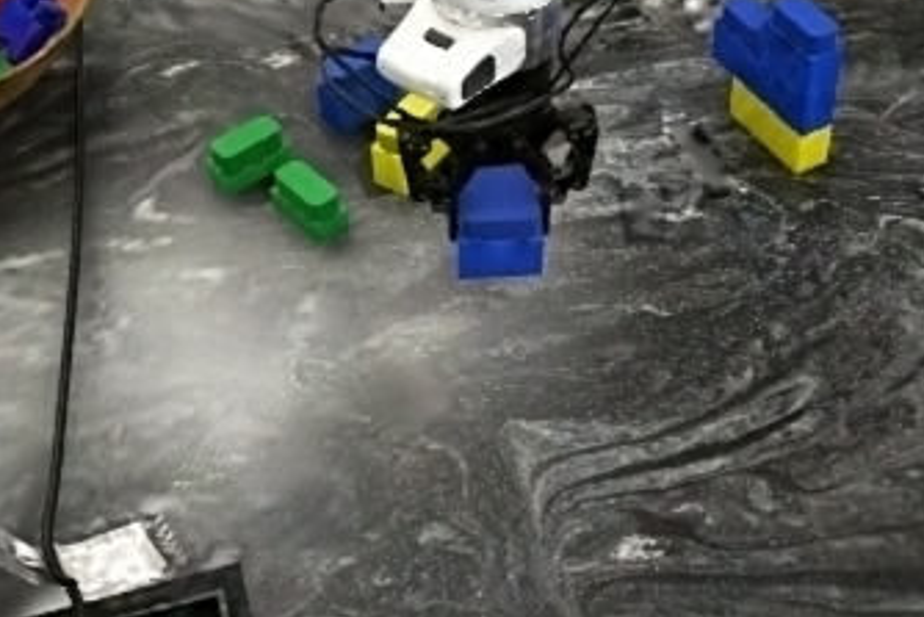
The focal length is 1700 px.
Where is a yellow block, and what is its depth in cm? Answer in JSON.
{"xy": [800, 148], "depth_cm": 136.4}
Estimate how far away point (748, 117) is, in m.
1.416
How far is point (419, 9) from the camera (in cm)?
109.4
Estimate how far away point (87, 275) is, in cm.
132.9
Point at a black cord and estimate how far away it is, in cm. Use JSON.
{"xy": [67, 347], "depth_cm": 124.5}
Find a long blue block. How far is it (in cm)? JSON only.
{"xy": [745, 65], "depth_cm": 138.9}
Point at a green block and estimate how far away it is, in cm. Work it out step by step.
Pixel: (231, 159)
Opposite edges: (210, 174), (281, 135)
Size in pixels = sqrt((281 - 210)^2 + (174 - 135)^2) = 81 px
True size ≈ 6.7 cm
Distance from the camera = focal length * true size / size in pixels = 1700 * 6.7 / 81 = 140.6 cm
